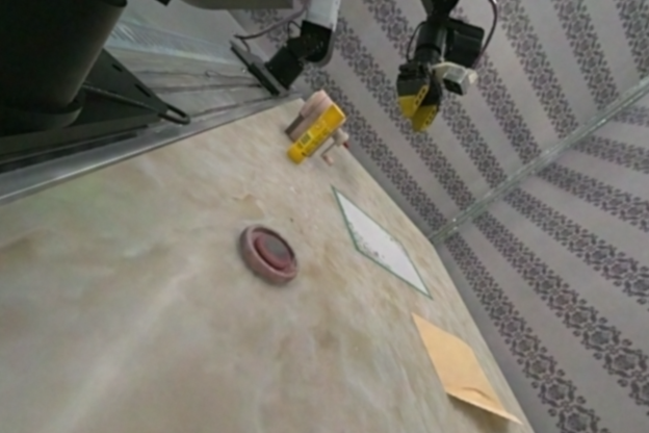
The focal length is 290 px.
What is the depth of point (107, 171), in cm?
15.8
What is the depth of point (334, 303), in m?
0.259
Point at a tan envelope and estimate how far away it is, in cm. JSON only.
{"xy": [452, 376], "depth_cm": 37.0}
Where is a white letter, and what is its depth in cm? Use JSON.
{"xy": [374, 248], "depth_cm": 46.8}
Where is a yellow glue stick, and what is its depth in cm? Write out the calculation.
Pixel: (304, 144)
Endpoints: (290, 159), (325, 124)
Apparent size = sqrt((325 - 290)^2 + (159 - 124)^2) = 49 px
True size: about 7.0 cm
Distance = focal length * true size / apparent size = 290 * 7.0 / 49 = 41.4 cm
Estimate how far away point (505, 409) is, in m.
0.478
